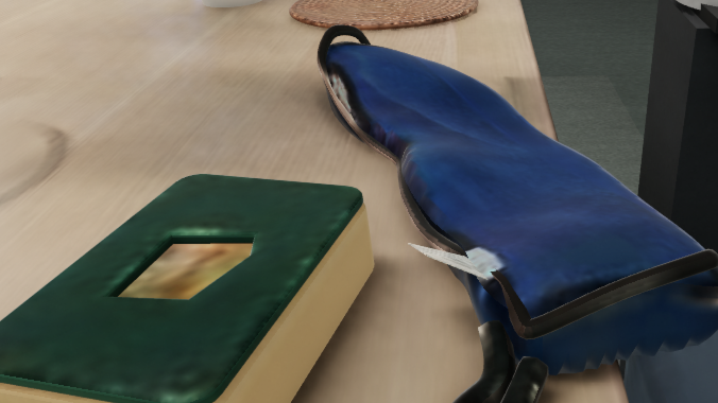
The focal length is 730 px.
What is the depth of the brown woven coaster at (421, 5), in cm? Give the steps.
Physical size ≈ 15.5 cm
Edge pixels: (289, 10), (478, 2)
Apparent size = √((478 − 289)² + (10 − 2)²) = 189 px
Distance = focal length × physical size ÷ apparent size = 730 × 15.5 ÷ 189 = 59.9 cm
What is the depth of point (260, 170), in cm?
33.3
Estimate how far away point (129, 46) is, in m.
0.52
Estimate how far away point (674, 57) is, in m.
0.60
